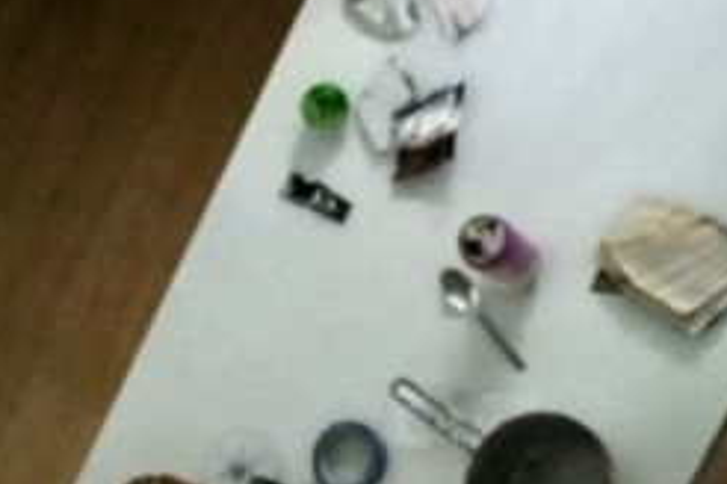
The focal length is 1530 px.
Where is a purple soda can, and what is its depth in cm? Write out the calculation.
Position in the image: (503, 243)
Edges: (481, 275), (516, 229)
Span in the image = sqrt((516 - 481)**2 + (275 - 229)**2) = 58 px
True span ~ 6.5 cm
Depth = focal length * true span / span in the image = 1530 * 6.5 / 58 = 171.5 cm
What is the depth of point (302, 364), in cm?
198.3
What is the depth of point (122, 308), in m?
3.065
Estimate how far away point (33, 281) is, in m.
3.197
